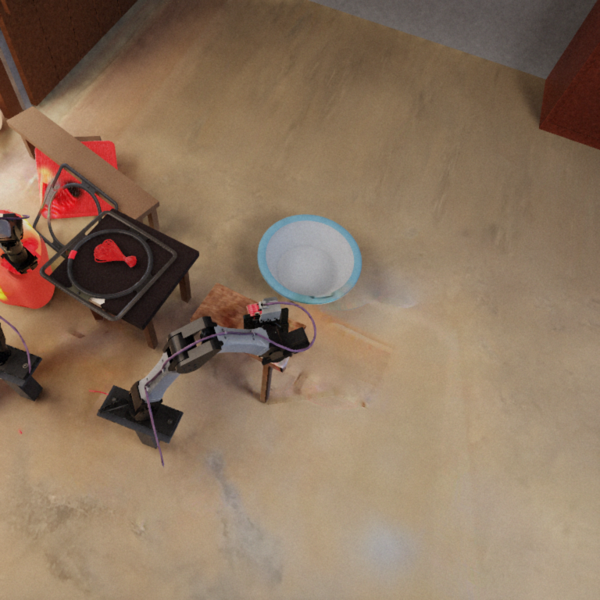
The camera is separated from point (x=403, y=297) by 7.0 ft.
The distance separating point (x=553, y=515) and point (x=582, y=376) is roughly 1.9 ft.
The estimated distance from point (x=258, y=209) to point (x=376, y=469) is 4.0 ft.
Looking at point (x=462, y=301) and point (x=376, y=469), the camera sits closer to point (x=376, y=469).
Point (x=331, y=82) is at a depth of 9.0 ft.
